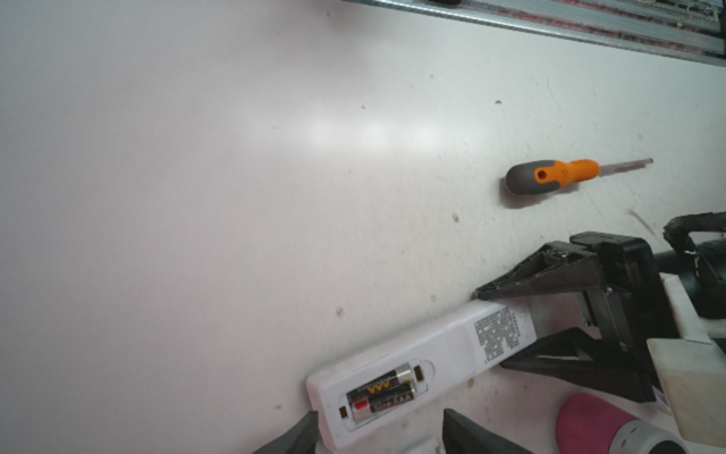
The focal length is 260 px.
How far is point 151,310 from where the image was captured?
0.16 meters

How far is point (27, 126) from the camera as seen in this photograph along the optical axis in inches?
6.07

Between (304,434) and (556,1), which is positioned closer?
(304,434)

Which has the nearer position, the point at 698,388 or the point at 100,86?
the point at 698,388

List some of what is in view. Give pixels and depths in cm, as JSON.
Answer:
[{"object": "white remote control", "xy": [473, 331], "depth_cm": 19.4}]

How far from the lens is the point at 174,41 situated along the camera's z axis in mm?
178

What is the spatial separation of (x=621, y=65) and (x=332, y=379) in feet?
1.43

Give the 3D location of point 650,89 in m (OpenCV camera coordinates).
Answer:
(0.333, -0.160, 0.300)

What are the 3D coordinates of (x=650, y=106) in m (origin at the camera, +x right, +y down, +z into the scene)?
(0.330, -0.139, 0.297)

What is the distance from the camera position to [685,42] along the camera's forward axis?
33.1cm

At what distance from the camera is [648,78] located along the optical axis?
11.83 inches

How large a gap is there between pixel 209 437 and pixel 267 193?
16.1 cm

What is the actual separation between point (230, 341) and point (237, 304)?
0.93 inches

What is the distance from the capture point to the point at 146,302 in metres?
0.16

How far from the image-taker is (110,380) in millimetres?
154

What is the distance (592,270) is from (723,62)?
458 mm

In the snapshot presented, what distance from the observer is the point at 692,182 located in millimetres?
304

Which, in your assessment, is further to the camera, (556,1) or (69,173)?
(556,1)
